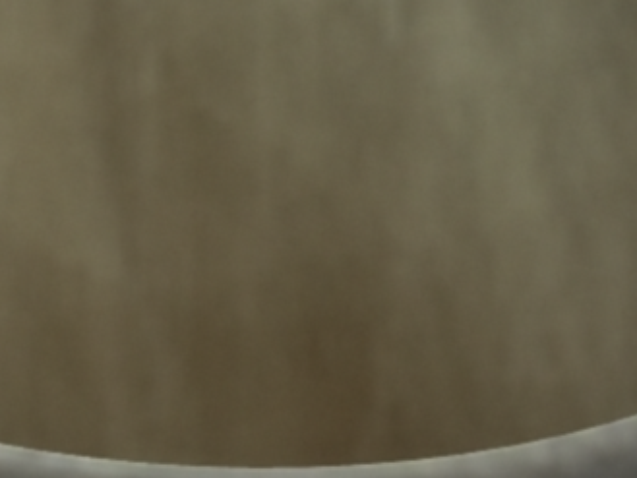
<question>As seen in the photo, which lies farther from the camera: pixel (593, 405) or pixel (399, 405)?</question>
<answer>pixel (399, 405)</answer>
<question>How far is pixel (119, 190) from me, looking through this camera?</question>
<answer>0.139m</answer>
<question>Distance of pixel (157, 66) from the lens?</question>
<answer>0.133m</answer>
